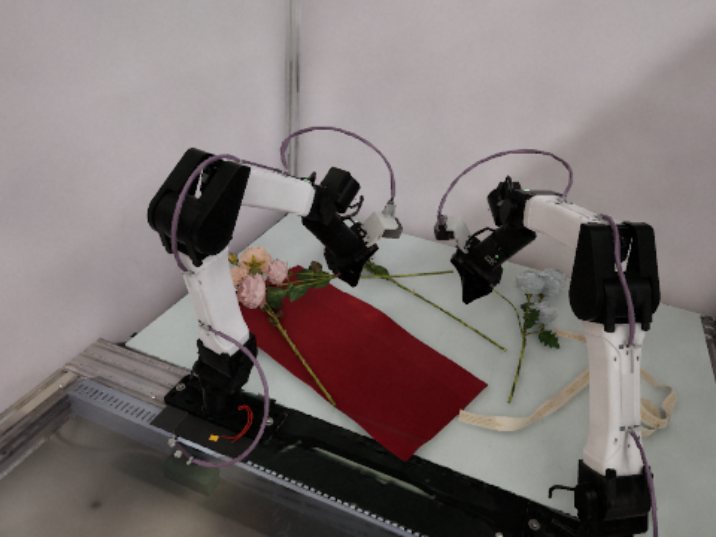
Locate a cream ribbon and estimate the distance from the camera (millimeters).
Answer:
[497,421], 927 millimeters

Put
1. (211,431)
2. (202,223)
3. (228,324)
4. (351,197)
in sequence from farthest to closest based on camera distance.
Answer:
(351,197) → (211,431) → (228,324) → (202,223)

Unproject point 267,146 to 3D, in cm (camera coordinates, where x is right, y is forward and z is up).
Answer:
(-24.2, 144.2, 32.7)

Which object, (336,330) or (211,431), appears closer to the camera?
(211,431)

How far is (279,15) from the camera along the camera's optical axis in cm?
132.5

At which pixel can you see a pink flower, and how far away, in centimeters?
(249, 288), 99.5 centimeters

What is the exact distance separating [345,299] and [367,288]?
0.254 feet

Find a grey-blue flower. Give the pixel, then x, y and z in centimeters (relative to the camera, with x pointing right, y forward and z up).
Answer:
(537, 312), at (38.9, 113.6, -9.5)

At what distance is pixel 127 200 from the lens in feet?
3.339

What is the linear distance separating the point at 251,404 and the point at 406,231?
77.9 cm

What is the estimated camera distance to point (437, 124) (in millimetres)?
1351

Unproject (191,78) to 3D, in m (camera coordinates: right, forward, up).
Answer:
(-0.336, 1.089, 0.385)

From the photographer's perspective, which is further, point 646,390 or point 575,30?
point 575,30

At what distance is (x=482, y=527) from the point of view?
76.6 cm

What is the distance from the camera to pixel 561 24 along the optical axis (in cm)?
113.6

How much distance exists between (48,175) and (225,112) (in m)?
0.471

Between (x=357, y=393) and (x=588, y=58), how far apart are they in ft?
2.852

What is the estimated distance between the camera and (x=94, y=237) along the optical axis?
38.14 inches

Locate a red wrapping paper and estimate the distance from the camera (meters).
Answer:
(319, 322), 1.135 meters

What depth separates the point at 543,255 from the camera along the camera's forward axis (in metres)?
1.406

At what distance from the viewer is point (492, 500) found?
80.3 centimetres
